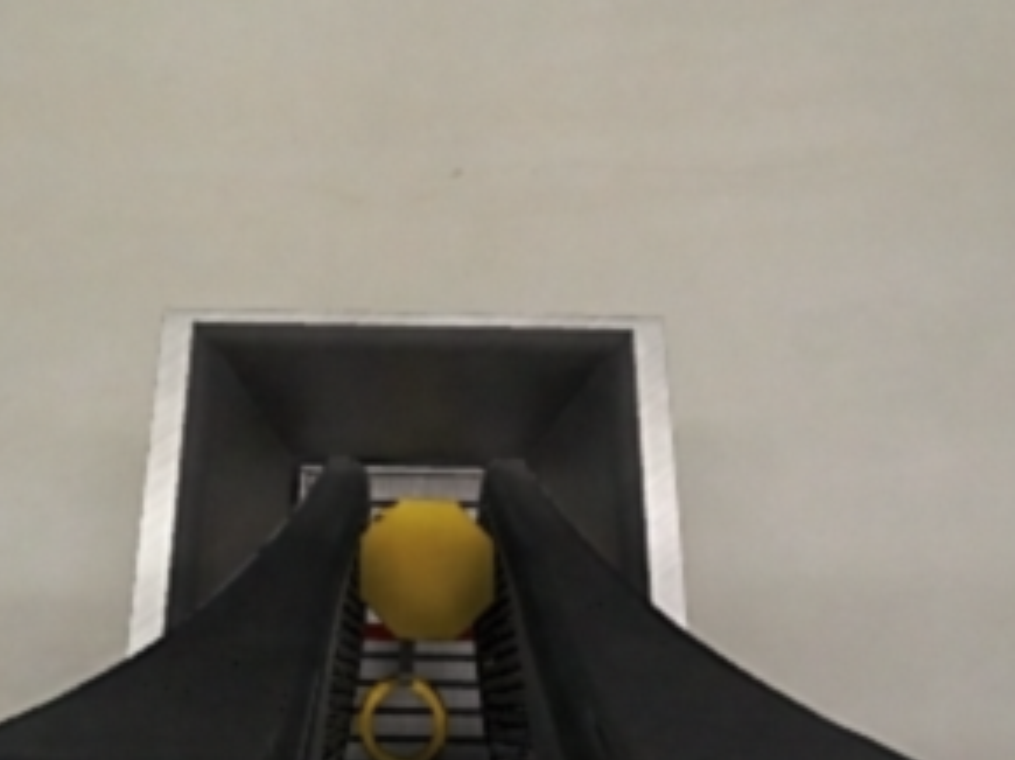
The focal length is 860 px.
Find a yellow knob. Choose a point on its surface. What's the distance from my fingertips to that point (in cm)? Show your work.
Where the fingertips would meet: pixel (422, 525), depth ≈ 12.0 cm
Yellow knob: pixel (400, 562), depth ≈ 9.5 cm
Ahead = object depth − fingertip depth = 9.5 − 12.0 = -2.5 cm
Right of the fingertips ≈ -0.3 cm
Down from the fingertips ≈ -0.1 cm
Total distance = √(ahead² + right² + down²) = √((-2.5)² + (-0.3)² + (-0.1)²) = 2.5 cm
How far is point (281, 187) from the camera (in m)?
0.29
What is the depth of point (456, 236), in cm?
28.9
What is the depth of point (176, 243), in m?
0.29
